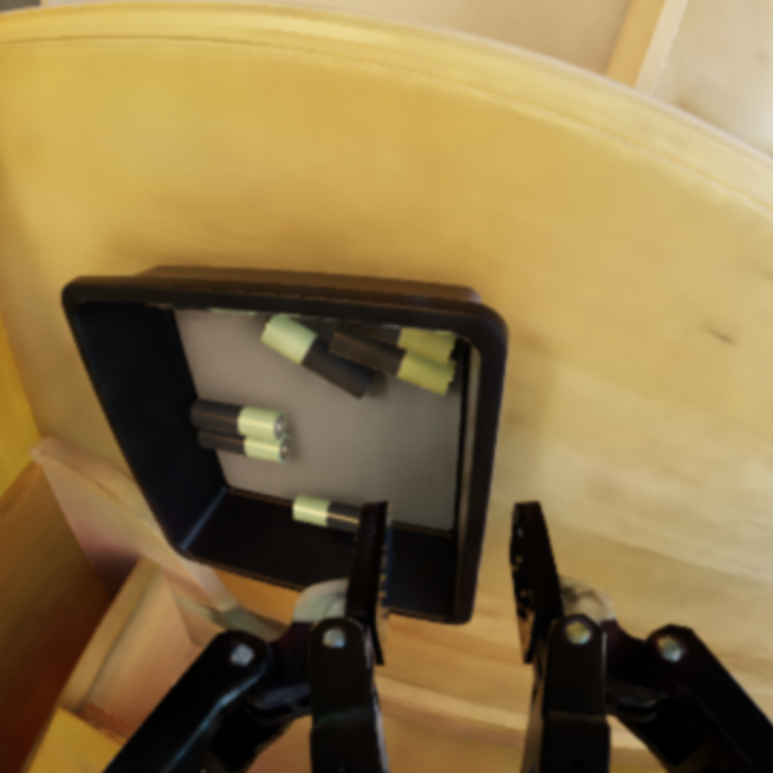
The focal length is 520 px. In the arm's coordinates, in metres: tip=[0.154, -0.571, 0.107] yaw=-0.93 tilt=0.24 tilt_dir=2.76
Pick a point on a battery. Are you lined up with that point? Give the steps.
Battery: pixel (270, 425)
Where the gripper would land: (472, 434)
Gap right in the image ≈ -0.096 m
Gap up in the image ≈ -0.040 m
Image right, in the arm's axes = (cos(yaw), sin(yaw)) = (cos(-0.93), sin(-0.93)) = (0.598, -0.802)
Image up, in the arm's axes = (-sin(yaw), cos(yaw)) = (0.802, 0.598)
Move = gap right × image right + gap up × image up = -0.096 × (0.598, -0.802) + (-0.040) × (0.802, 0.598) = (-0.089, 0.053) m
Target = tip + move = (0.154, -0.571) + (-0.089, 0.053) = (0.065, -0.518) m
Distance to move = √((-0.089)² + 0.053²) = 0.104 m
Lined up (within 0.02 m)? 0.104 ≥ 0.02, so no
